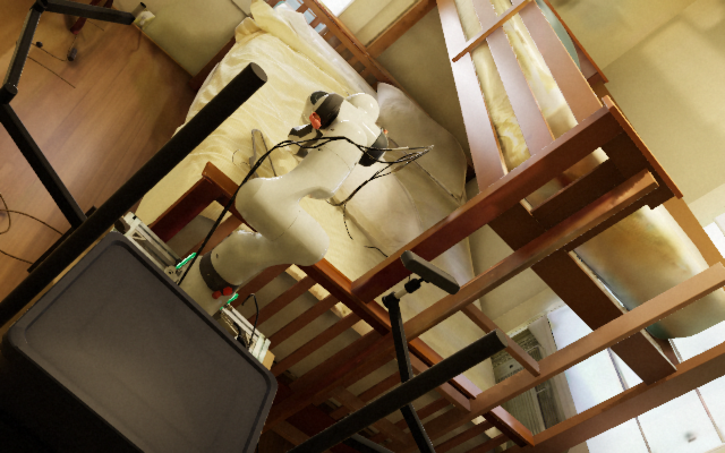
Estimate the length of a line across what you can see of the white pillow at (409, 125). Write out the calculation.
Real span ≈ 66.5 cm
Edges: (377, 96), (465, 177)
Span in the image = √((465 − 377)² + (177 − 96)²) = 120 px
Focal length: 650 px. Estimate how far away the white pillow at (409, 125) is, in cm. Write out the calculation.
Distance = focal length × real span / span in the image = 650 × 66.5 / 120 = 360.2 cm
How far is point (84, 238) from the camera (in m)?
1.078
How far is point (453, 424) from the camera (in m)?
2.232
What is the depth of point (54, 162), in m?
2.645
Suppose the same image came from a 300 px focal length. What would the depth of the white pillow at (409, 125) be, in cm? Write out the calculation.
Distance = focal length × real span / span in the image = 300 × 66.5 / 120 = 166.2 cm
